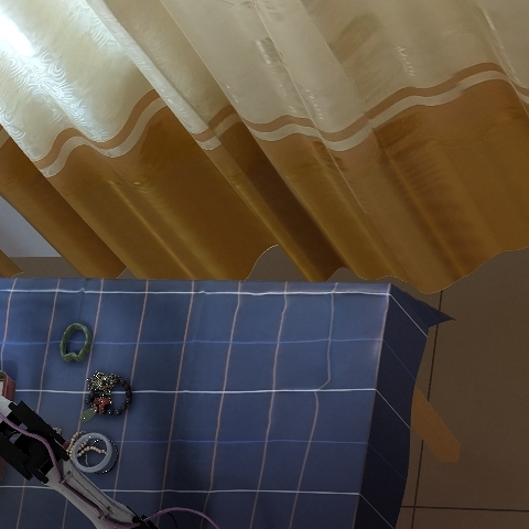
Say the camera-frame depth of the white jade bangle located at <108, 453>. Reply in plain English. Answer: That's 4.31 m.
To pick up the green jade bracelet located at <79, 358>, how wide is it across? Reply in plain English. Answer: Approximately 0.06 m.
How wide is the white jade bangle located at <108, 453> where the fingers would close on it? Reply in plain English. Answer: Somewhere near 0.08 m.
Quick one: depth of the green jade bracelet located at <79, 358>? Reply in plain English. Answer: The camera is 4.42 m from the green jade bracelet located at <79, 358>.
